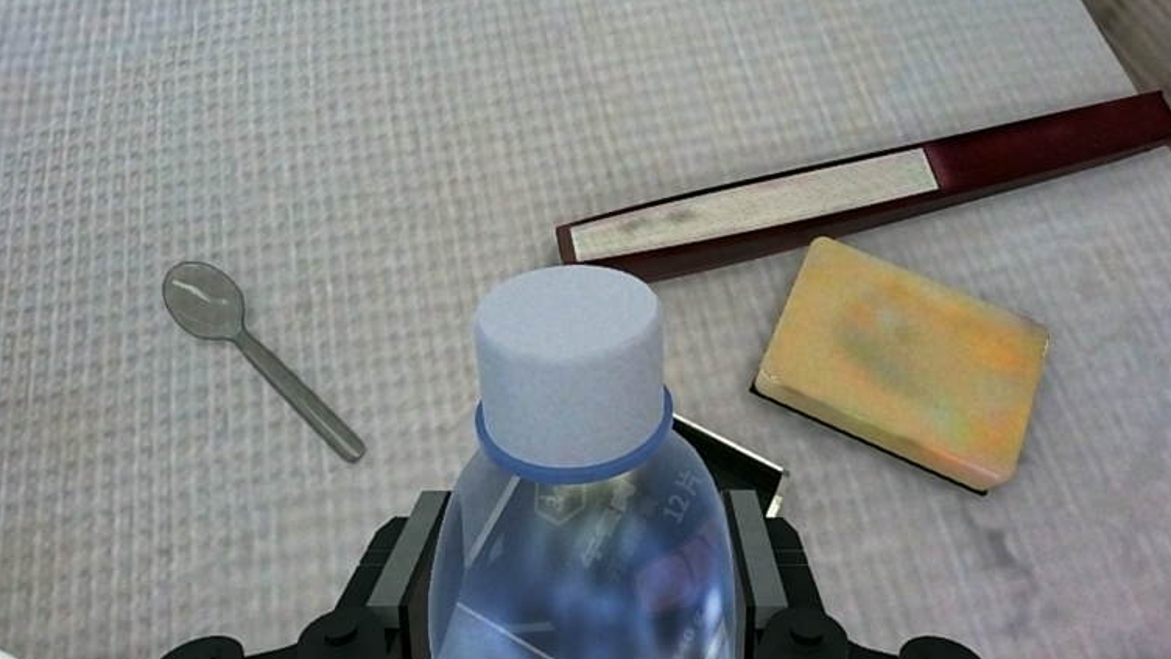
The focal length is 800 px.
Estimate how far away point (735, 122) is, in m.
0.43
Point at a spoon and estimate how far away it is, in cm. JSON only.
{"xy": [198, 293], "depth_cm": 38.2}
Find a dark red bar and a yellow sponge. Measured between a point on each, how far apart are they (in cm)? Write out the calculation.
Dark red bar: at (647, 253), depth ≈ 36.5 cm
Yellow sponge: at (893, 346), depth ≈ 34.1 cm
Gap across the image ≈ 11.1 cm
Depth gap = 36.5 − 34.1 = 2.4 cm
Total distance = √(gap across the image² + depth gap²) = √(11.1² + 2.4²) = 11.4 cm
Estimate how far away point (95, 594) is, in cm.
32.9
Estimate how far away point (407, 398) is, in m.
0.36
